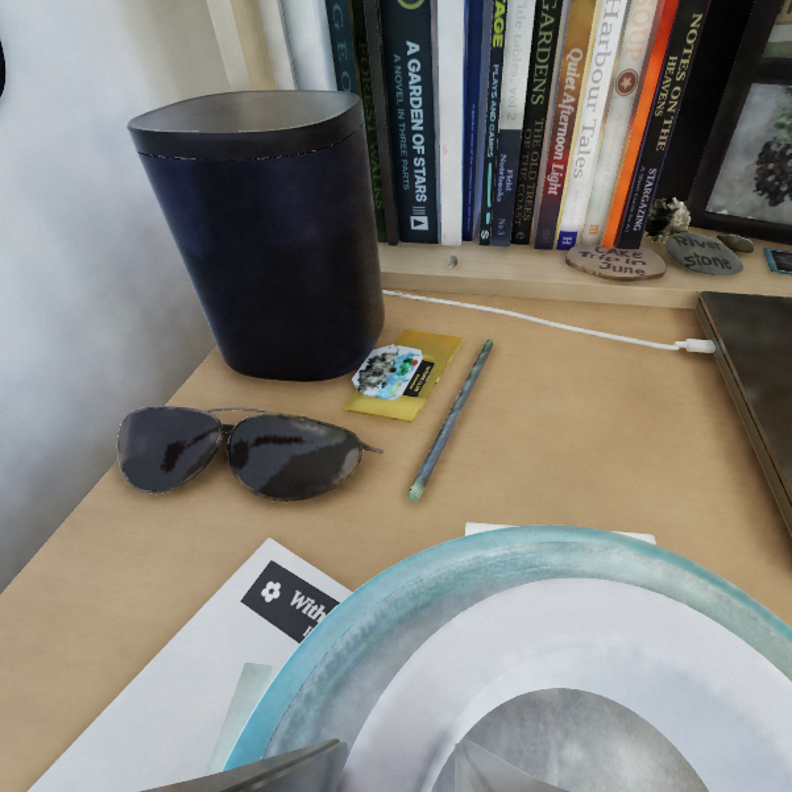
### How much is the width of the black speaker located at <224, 178>?
From the image, the width of the black speaker located at <224, 178> is estimated at 12.2 centimetres.

### Which would the camera see as farther away: the book located at <521, 226> or the black speaker located at <224, 178>?
When the book located at <521, 226> and the black speaker located at <224, 178> are compared by camera distance, the farther is the book.

### How far does the black speaker located at <224, 178> sit from the sunglasses located at <286, 472>?
A straight line from the sunglasses located at <286, 472> to the black speaker located at <224, 178> would be 15.7 centimetres long.

